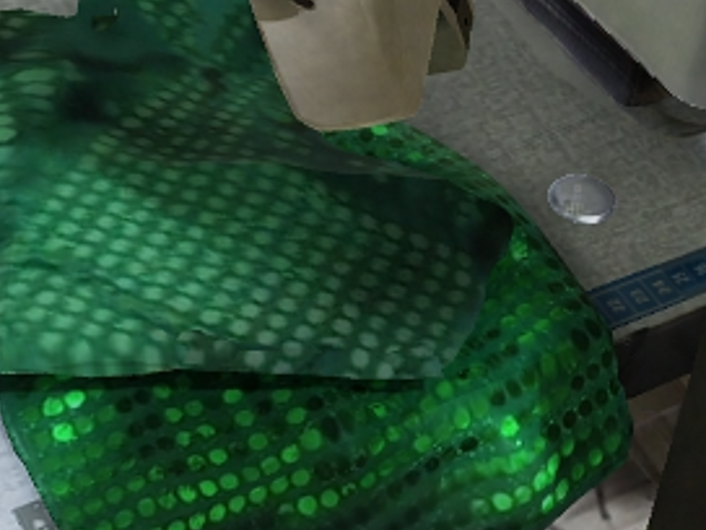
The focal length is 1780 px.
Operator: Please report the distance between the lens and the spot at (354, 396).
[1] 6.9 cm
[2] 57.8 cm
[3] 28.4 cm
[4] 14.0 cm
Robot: 2
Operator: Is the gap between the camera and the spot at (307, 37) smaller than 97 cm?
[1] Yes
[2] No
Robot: 1
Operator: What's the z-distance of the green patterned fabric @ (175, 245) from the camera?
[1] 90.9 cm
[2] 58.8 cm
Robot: 2
